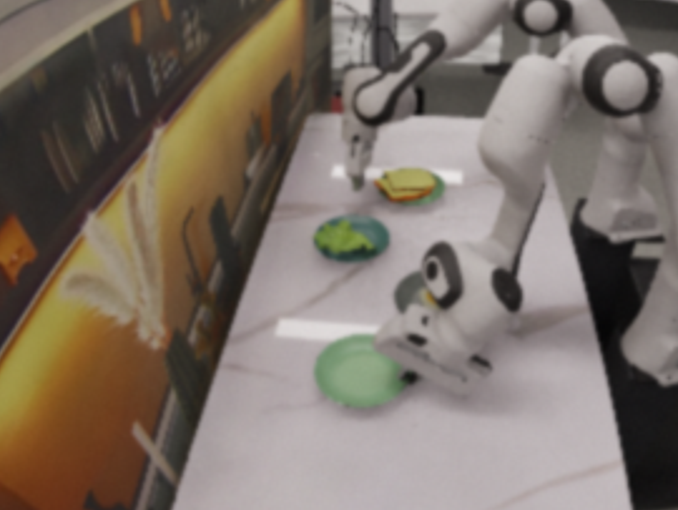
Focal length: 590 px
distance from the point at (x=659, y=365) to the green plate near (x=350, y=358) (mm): 602
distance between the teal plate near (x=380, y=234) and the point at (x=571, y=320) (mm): 487
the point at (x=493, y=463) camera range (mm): 925
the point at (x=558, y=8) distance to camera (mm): 1032
